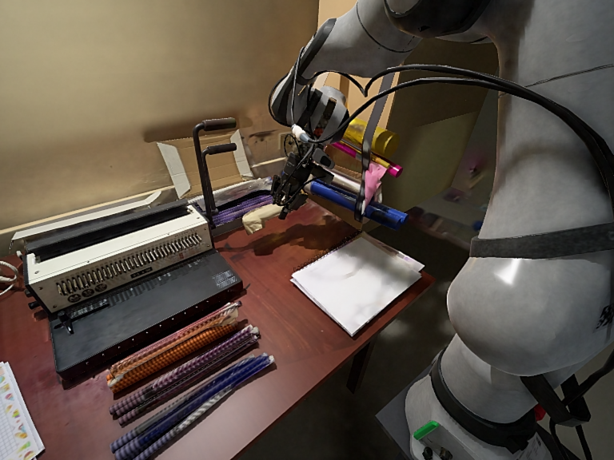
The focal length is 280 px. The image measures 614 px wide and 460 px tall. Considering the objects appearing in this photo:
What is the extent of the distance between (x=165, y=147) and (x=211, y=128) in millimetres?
335

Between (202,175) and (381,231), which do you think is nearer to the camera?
(202,175)

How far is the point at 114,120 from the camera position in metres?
0.798

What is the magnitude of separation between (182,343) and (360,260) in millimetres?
480

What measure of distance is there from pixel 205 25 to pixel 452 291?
97.9 cm

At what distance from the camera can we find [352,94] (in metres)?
1.057

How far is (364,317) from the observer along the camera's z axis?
62.5 cm

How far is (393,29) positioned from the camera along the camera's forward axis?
0.375 m

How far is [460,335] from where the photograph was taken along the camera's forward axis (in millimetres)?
261

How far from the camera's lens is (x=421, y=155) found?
2.139m

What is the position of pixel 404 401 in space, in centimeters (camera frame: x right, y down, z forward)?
(17.5, 30.9, 50.2)

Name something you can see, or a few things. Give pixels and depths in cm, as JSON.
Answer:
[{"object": "blue spiral coils", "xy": [147, 444], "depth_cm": 42.5}, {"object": "orange spiral coils", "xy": [161, 352], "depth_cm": 51.2}, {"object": "dark strap", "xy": [369, 131], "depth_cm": 89.0}]

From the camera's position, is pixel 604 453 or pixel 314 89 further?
pixel 604 453

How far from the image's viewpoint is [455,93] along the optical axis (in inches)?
79.57

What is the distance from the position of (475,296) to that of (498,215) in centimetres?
8.3

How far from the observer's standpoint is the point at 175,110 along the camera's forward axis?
0.887 meters

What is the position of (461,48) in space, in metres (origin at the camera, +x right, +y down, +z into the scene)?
(0.992, -1.167, 1.790)

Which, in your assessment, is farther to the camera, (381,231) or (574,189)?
(381,231)
